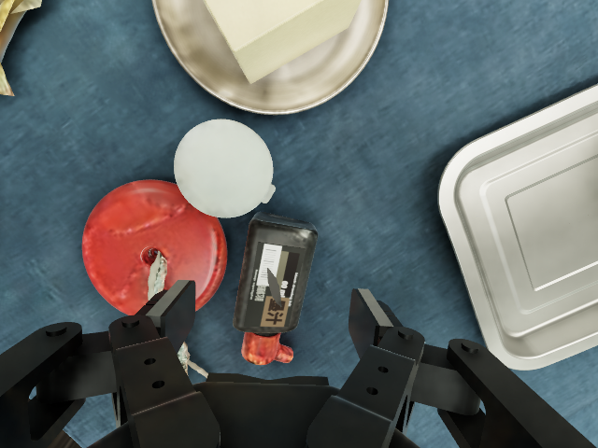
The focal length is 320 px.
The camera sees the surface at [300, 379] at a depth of 8.2 cm.
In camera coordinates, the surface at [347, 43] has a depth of 20.1 cm.
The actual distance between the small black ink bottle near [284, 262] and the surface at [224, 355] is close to 10.3 cm.
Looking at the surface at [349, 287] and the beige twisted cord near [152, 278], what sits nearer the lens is the beige twisted cord near [152, 278].
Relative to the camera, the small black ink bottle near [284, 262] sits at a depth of 20.0 cm.
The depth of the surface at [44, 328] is 9.3 cm.
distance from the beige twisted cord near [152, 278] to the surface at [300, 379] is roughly 15.1 cm
